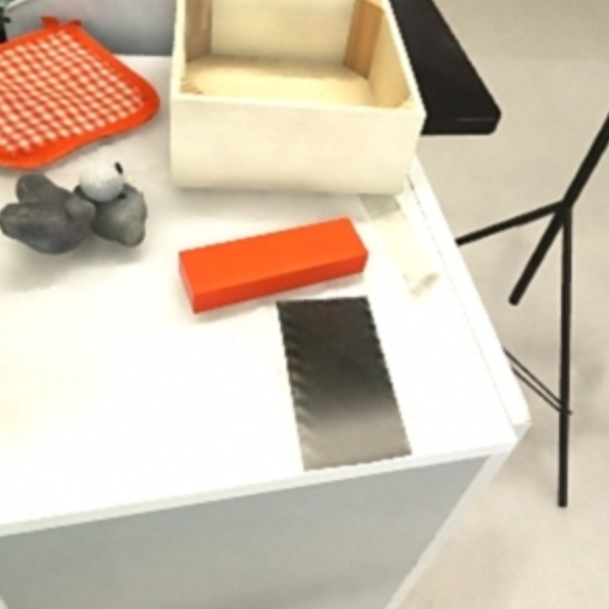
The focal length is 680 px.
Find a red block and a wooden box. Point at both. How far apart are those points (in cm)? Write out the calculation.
Red block: pixel (298, 254), depth ~ 33.9 cm
Wooden box: pixel (321, 55), depth ~ 47.6 cm
Difference in the image plane ~ 13.3 cm
Depth difference = 47.6 - 33.9 = 13.7 cm
Straight-line distance = sqrt(difference in the image plane**2 + depth difference**2) = sqrt(13.3**2 + 13.7**2) = 19.1 cm
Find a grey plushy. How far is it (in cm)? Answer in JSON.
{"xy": [123, 215], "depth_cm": 32.2}
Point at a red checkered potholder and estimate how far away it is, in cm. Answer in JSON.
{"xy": [46, 98], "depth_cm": 39.1}
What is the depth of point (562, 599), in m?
1.07
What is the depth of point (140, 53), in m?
0.47
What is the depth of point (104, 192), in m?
0.32
